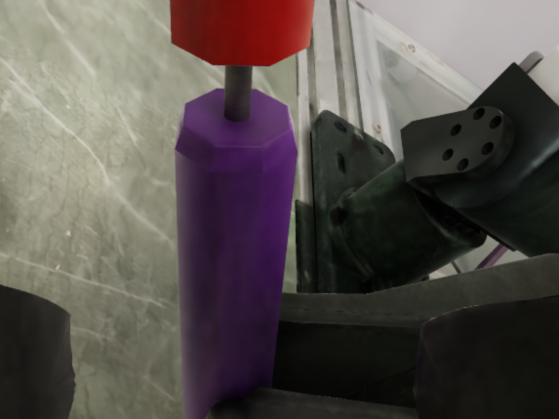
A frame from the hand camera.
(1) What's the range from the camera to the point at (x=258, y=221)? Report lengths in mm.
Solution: Roughly 76mm.
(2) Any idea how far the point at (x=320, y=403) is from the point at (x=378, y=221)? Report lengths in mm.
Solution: Roughly 265mm.
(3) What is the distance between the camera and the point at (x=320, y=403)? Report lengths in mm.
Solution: Roughly 102mm.
